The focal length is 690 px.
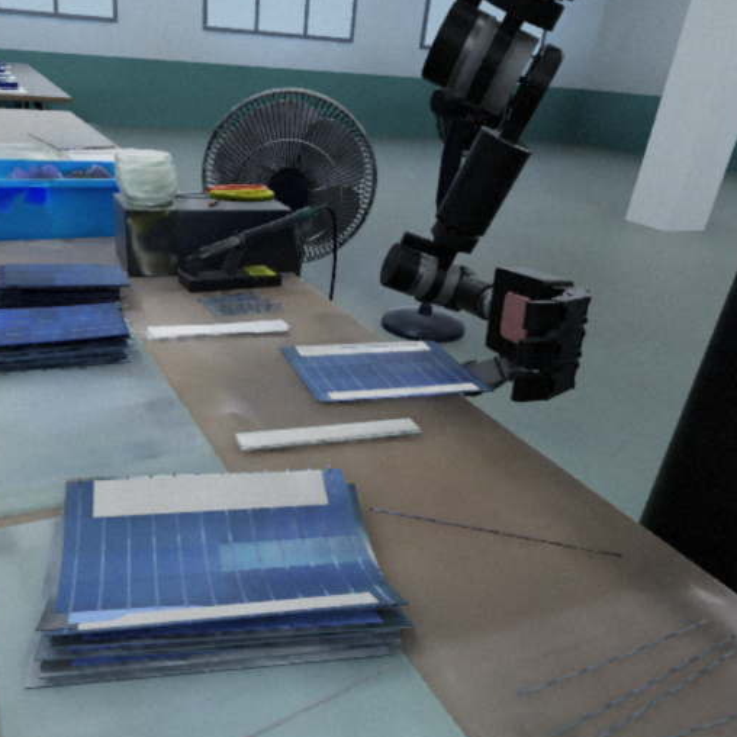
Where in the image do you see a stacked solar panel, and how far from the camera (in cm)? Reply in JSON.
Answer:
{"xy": [200, 536], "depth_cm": 46.6}

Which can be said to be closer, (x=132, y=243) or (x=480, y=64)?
(x=480, y=64)

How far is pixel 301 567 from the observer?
1.484 ft

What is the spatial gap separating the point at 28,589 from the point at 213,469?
192mm

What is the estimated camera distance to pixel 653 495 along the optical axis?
2.199 ft

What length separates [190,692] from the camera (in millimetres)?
354

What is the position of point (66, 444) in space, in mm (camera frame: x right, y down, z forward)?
(-268, 69, 575)

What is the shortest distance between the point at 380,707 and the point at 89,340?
1.697 feet

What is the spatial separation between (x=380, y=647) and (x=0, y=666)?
0.22 m

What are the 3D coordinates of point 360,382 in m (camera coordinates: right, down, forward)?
(-0.013, 0.021, 0.778)

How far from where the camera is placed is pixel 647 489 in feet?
7.11

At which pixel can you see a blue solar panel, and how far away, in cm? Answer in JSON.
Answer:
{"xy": [370, 360], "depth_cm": 84.2}

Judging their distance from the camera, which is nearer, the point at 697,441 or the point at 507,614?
the point at 507,614

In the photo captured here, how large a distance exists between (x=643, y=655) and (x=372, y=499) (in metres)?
0.22

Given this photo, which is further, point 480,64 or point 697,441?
point 480,64

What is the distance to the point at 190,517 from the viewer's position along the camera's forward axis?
47.8 cm

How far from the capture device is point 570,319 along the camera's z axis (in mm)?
733

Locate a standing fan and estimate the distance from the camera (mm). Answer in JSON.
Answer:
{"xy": [285, 128], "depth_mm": 1427}

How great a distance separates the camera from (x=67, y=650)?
1.144 feet

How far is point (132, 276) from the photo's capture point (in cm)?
104.6
